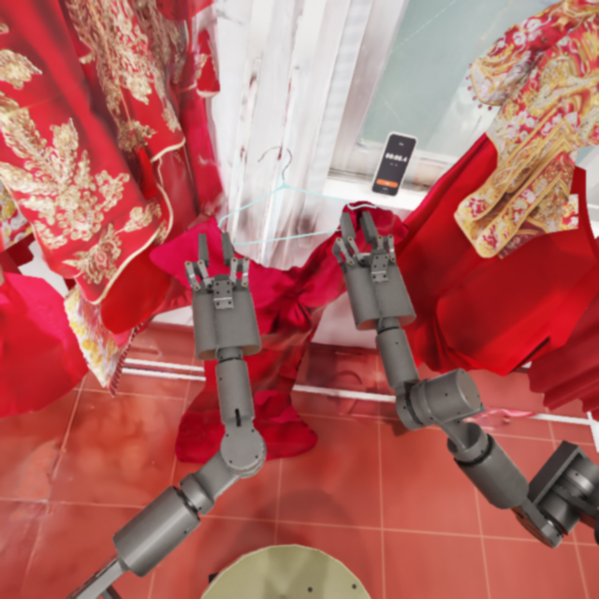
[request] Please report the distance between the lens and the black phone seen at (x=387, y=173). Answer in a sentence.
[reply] It's roughly 48 inches from the lens.
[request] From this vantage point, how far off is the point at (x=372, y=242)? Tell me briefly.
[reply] 31 inches or so.
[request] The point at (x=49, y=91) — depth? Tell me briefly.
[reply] Roughly 19 inches.
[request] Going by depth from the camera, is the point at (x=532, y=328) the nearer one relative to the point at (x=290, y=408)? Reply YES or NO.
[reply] YES
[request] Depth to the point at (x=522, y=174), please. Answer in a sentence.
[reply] I'd say 31 inches.
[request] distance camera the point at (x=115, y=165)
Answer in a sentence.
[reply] I'd say 24 inches.
